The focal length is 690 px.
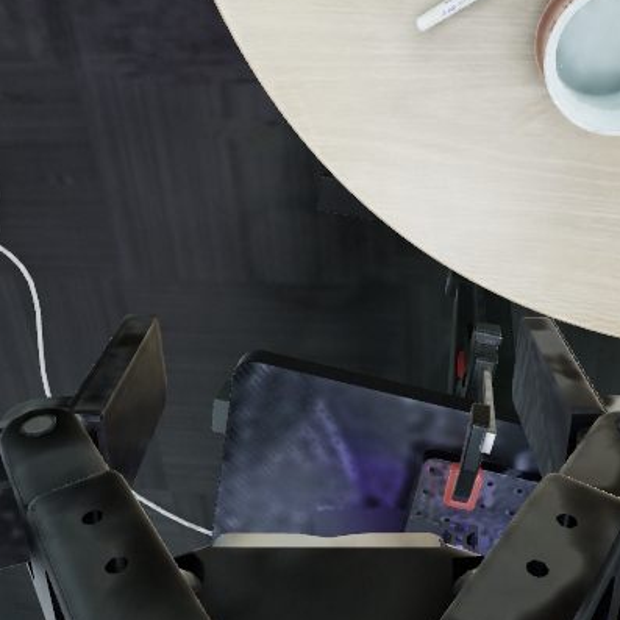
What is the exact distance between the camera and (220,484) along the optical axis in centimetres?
67.0

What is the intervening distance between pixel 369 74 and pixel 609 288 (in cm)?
26.2

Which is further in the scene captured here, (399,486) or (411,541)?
(399,486)

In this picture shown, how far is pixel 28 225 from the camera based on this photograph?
1538 millimetres

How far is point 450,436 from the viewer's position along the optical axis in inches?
22.96

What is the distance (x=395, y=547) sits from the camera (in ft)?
0.295

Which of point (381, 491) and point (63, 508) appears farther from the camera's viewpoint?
point (381, 491)

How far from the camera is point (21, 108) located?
1.404m

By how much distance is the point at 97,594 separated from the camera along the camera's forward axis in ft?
0.251

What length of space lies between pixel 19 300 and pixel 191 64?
28.59 inches

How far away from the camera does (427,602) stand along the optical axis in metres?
0.081

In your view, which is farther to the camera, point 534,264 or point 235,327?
point 235,327

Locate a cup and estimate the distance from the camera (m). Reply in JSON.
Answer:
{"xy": [611, 42], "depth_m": 0.460}

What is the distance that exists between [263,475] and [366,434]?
113mm

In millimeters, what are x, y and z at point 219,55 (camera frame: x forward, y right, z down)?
(1258, -167, -471)

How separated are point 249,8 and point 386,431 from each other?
36.1cm

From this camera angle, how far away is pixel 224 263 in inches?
57.97

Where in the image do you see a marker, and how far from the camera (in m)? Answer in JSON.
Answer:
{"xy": [459, 3], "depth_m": 0.468}

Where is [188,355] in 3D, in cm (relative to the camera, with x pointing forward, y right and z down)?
(161.3, -27.7, 10.2)
